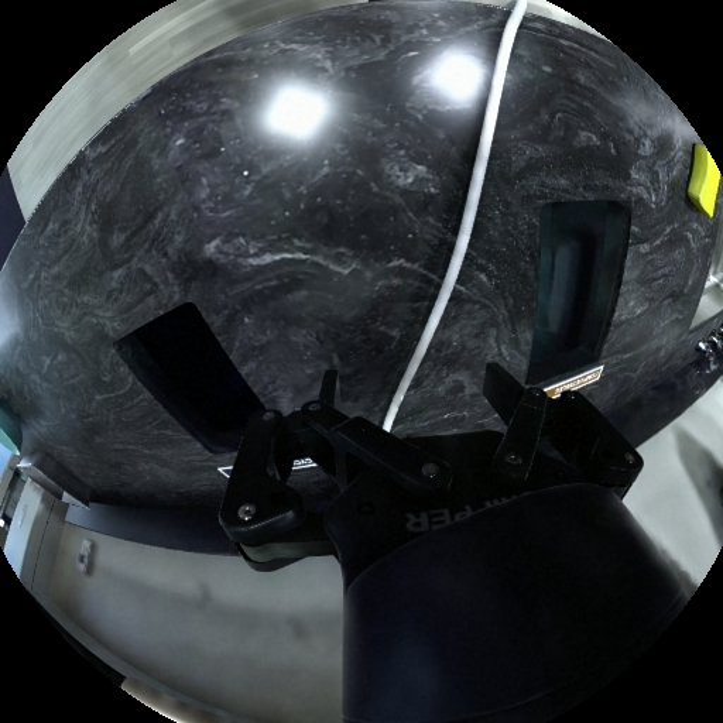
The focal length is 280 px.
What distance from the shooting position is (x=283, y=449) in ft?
0.351

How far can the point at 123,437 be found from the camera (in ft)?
1.037

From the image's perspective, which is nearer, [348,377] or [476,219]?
[476,219]

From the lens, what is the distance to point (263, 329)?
0.756 ft

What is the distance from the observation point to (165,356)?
1.372 feet

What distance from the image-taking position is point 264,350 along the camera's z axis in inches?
9.63

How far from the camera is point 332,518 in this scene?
6.4 centimetres

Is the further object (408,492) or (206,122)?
(206,122)

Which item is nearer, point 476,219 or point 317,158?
point 317,158

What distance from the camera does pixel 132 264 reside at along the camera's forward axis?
0.562ft

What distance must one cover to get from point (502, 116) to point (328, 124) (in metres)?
0.126

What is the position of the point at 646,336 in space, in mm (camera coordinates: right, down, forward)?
(467, -41, 288)

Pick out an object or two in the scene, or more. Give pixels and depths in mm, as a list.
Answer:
- white power cable [431,326]: 211 mm

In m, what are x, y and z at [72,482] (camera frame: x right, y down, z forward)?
(-0.772, 0.323, 0.406)

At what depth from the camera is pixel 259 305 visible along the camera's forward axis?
215mm

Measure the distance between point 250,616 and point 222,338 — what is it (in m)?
0.490

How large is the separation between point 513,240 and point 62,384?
0.579m

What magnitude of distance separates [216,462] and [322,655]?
0.362 m
